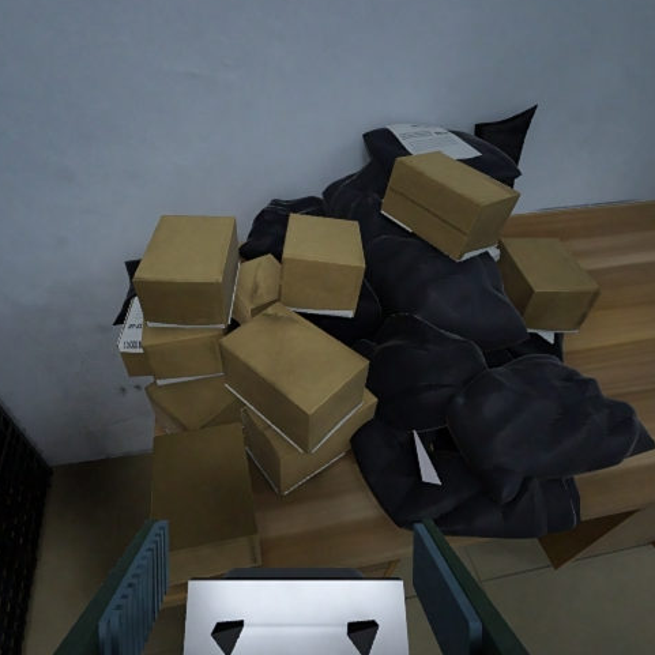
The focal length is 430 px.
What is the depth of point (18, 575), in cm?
98.9
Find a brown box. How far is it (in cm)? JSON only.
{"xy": [174, 259], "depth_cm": 45.4}
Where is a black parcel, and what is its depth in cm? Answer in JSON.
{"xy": [564, 420], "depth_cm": 41.9}
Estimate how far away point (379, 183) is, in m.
0.672
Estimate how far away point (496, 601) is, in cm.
103.4
